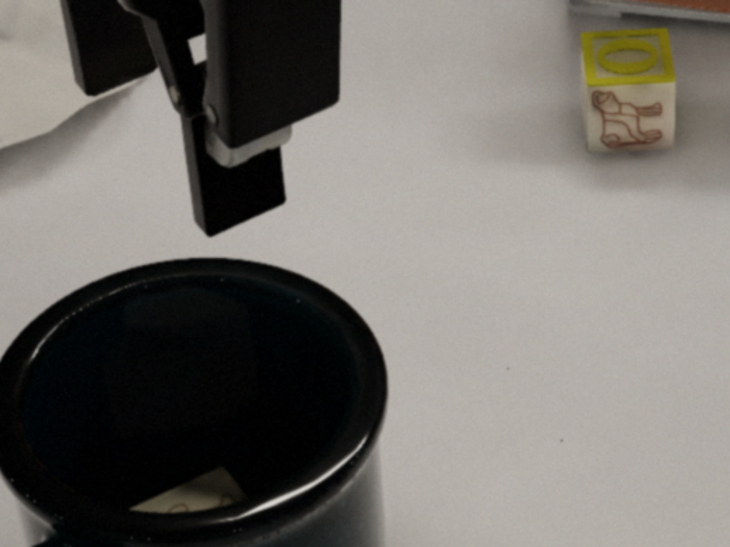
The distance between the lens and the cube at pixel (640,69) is 843 mm.
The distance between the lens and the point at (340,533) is 645 mm.
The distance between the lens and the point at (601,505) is 740 mm.
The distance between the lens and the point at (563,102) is 881 mm.
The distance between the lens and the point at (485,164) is 859 mm.
